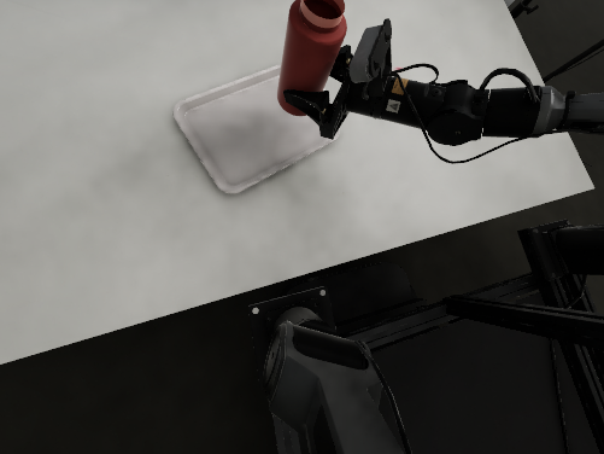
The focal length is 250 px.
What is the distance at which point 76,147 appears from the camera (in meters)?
0.41

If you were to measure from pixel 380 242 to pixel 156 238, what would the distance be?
37.9cm

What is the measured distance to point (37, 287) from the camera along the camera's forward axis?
14.99 inches

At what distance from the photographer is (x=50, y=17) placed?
1.414 ft

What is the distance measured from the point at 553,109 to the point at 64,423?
4.898ft

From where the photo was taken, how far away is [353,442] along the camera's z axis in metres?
0.15

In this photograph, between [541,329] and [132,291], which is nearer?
[541,329]

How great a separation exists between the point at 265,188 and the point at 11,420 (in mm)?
1206

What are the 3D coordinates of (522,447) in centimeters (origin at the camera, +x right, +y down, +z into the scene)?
(40.4, 39.2, 47.5)

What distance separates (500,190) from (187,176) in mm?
665

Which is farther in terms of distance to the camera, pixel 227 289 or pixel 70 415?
pixel 70 415

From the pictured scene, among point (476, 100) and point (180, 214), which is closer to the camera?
point (476, 100)

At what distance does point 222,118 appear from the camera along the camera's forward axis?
1.492ft

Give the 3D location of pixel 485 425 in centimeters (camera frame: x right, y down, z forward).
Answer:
(33.1, 34.8, 46.9)

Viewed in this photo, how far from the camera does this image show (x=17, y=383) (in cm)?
97.7

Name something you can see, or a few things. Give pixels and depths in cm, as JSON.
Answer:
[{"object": "red sauce bottle", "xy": [302, 69], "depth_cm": 30.2}]

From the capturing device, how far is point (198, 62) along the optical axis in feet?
1.53

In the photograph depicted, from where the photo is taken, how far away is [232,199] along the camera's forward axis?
44.1 centimetres
